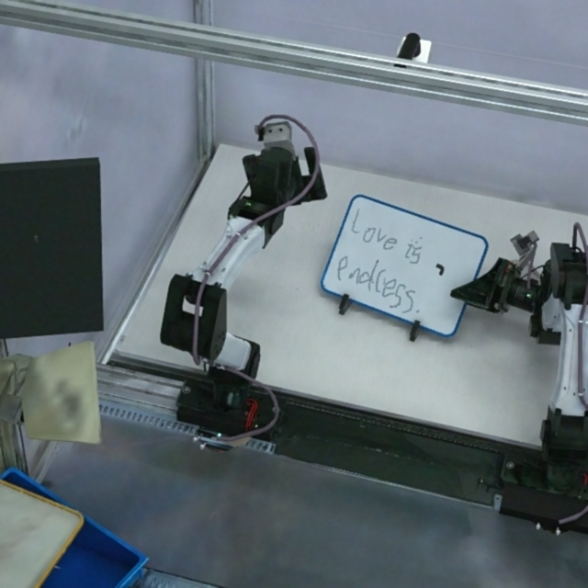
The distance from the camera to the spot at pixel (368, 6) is 2.76m.
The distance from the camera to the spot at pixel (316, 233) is 2.85m.
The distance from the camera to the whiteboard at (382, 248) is 2.66m.
